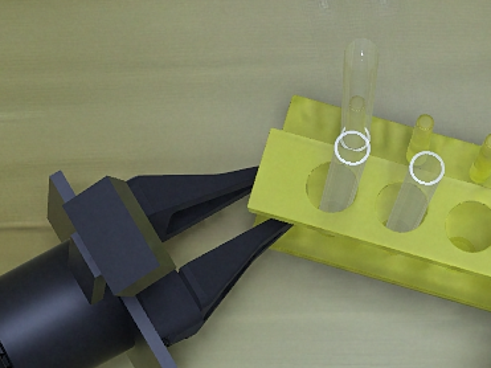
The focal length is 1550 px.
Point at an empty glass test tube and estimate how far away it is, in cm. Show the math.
Location: (420, 167)
Endpoints: (401, 185), (429, 199)
Size in the image = sqrt((429 - 401)**2 + (199 - 185)**2) = 31 px
Real size ~ 1.4 cm
Depth = focal length * real size / size in the image = 1550 * 1.4 / 31 = 70.0 cm
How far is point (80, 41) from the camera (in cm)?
80.6
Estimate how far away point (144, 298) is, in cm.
67.4
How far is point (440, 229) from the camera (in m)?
0.68
